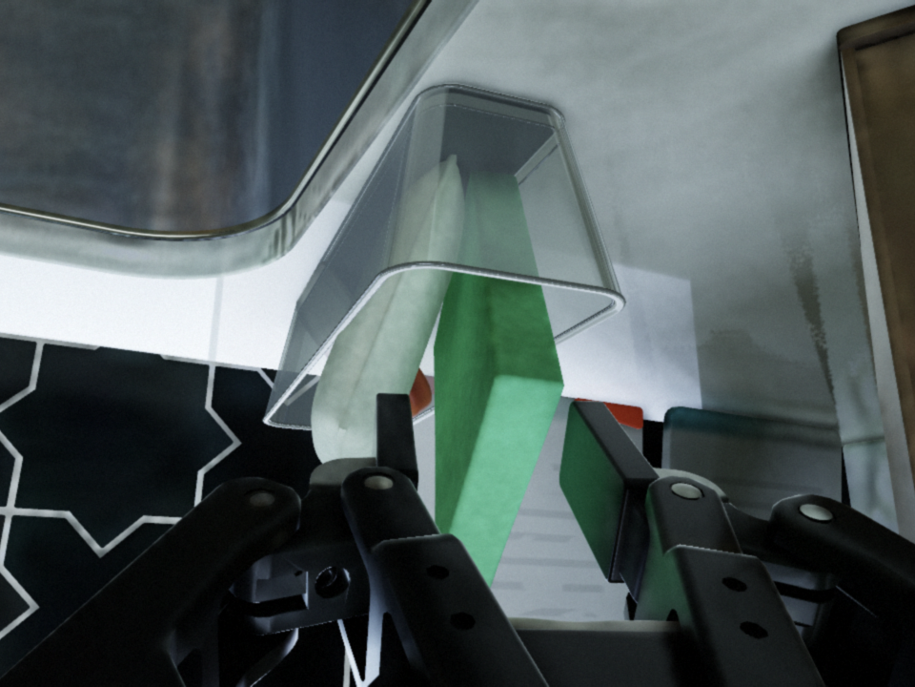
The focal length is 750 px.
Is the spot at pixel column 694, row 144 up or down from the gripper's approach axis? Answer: up
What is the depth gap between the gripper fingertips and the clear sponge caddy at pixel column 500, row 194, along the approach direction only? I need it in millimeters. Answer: 53
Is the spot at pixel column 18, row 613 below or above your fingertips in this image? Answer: below
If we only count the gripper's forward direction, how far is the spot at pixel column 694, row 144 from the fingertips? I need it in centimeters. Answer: 10
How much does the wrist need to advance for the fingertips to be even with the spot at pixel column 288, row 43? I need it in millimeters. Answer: 237
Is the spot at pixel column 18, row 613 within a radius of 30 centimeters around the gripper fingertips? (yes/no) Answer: no
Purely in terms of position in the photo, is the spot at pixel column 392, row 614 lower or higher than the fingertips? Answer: lower
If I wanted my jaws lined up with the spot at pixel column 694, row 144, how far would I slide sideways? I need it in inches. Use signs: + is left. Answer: -3
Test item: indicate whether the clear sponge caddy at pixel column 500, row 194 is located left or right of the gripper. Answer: right
